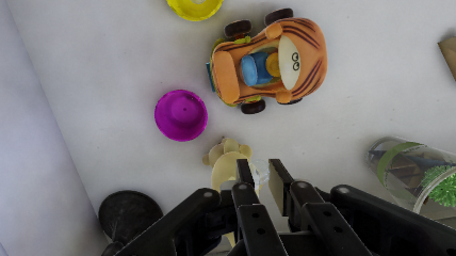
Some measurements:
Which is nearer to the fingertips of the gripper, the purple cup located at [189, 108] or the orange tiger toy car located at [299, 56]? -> The orange tiger toy car
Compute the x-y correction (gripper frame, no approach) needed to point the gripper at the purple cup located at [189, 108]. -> Left by 2.4 in, up by 0.9 in
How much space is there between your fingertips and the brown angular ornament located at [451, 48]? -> 10.4 in
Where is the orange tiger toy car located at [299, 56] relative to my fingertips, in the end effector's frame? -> Right by 1.9 in, up by 3.2 in, forward by 2.7 in
